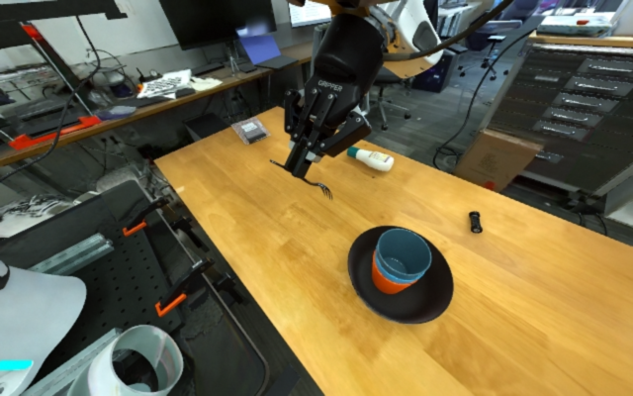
true width of the dark blue cup @ (407, 257) - 7.9cm
nearest to cam (the light blue cup @ (409, 281)|the dark blue cup @ (407, 257)) - The light blue cup
range the light blue cup @ (409, 281) to the orange cup @ (389, 288) - 5.5cm
the white bottle @ (376, 158) camera distance - 60.1cm
